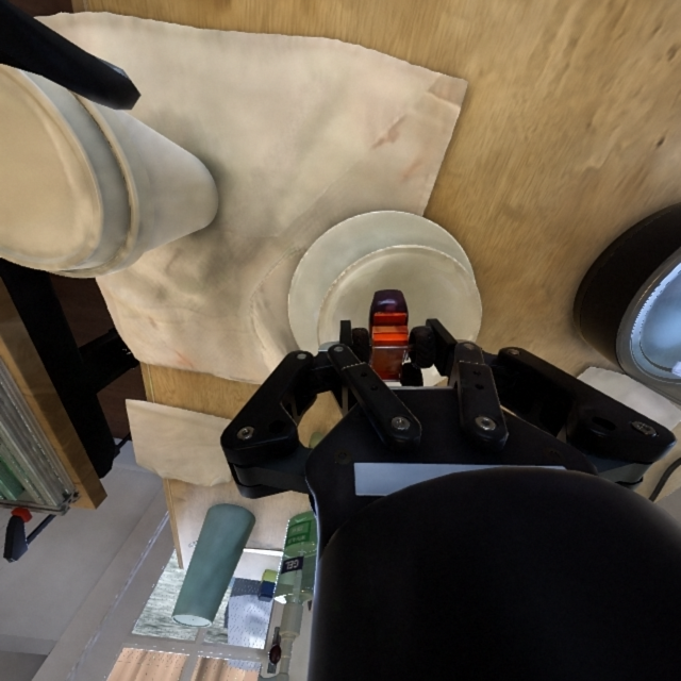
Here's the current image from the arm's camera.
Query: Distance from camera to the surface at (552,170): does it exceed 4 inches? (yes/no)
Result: yes
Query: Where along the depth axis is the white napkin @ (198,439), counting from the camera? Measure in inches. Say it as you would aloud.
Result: fourteen inches
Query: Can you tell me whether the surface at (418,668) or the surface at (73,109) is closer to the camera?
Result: the surface at (418,668)
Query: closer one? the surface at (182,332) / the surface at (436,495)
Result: the surface at (436,495)
